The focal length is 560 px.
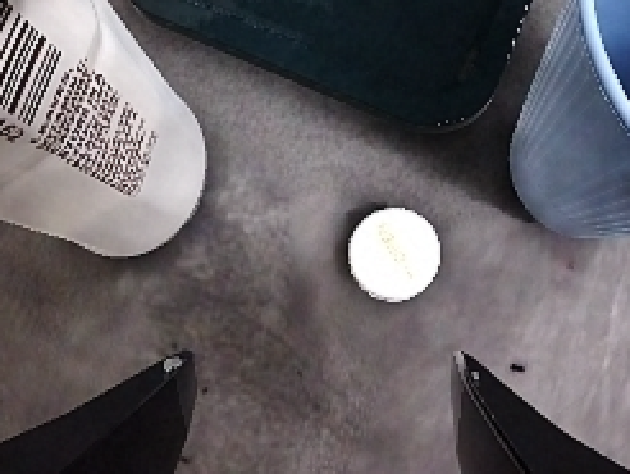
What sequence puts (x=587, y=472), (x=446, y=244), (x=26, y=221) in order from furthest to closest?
(x=446, y=244)
(x=26, y=221)
(x=587, y=472)

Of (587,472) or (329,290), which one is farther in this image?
(329,290)

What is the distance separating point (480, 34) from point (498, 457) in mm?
163

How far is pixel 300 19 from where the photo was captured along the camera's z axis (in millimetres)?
200

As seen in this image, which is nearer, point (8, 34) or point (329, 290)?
point (8, 34)

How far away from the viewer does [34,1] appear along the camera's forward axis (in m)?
0.08

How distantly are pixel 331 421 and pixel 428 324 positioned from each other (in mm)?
48

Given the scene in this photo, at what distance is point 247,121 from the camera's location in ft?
0.67

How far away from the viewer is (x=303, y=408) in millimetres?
188

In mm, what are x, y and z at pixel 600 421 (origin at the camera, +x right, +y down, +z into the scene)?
(101, 70, 178)

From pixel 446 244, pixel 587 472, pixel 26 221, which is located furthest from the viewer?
pixel 446 244

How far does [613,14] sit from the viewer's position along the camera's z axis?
140 millimetres

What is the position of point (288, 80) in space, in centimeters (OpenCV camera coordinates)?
(-1.1, -5.8, 20.5)

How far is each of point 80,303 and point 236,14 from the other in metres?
0.12

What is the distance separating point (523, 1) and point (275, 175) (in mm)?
117

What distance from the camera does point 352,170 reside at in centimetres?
19.8

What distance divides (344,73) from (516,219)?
0.08 m

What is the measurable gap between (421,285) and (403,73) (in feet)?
0.25

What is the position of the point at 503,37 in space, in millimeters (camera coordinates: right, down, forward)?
(69, -74, 190)

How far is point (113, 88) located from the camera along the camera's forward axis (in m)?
0.12

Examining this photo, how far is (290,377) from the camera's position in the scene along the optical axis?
190 millimetres

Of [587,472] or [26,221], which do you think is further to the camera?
[26,221]

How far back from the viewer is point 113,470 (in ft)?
0.28
